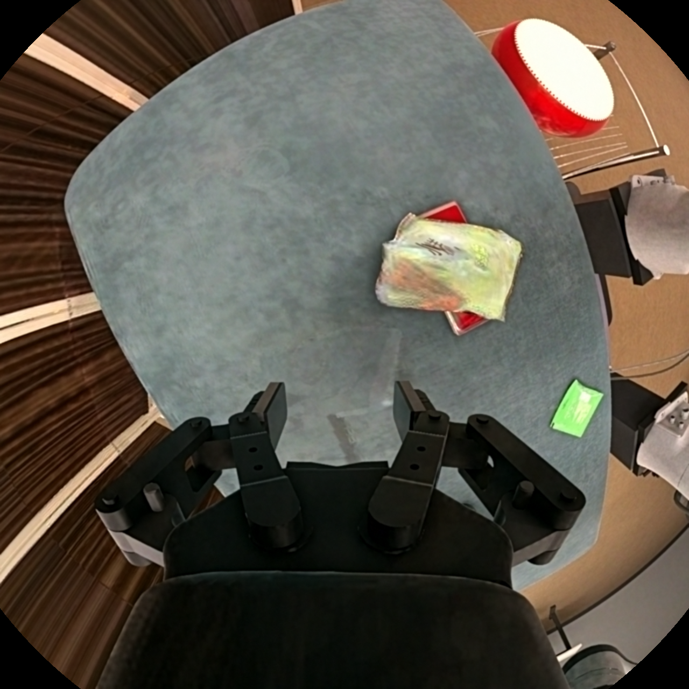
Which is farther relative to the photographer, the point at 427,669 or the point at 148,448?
the point at 148,448

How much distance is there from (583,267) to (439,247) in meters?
0.255

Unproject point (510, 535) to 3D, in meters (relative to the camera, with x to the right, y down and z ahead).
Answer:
(0.042, 0.049, 0.057)

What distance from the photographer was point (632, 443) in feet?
1.433

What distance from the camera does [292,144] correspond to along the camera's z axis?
0.991 ft

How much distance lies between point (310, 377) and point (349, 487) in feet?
1.016

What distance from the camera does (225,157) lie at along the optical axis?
0.305 metres

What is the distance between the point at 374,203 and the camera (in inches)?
12.71

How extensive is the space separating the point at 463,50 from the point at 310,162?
0.297m

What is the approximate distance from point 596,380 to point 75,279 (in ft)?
3.337

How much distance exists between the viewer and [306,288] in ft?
1.149

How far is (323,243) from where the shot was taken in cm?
33.6

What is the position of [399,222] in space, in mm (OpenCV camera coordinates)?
(64, -144, 328)

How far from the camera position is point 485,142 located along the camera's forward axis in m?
0.296

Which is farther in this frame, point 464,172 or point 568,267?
point 568,267

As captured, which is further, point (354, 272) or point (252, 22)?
point (252, 22)

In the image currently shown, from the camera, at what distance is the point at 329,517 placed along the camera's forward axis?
0.063 meters
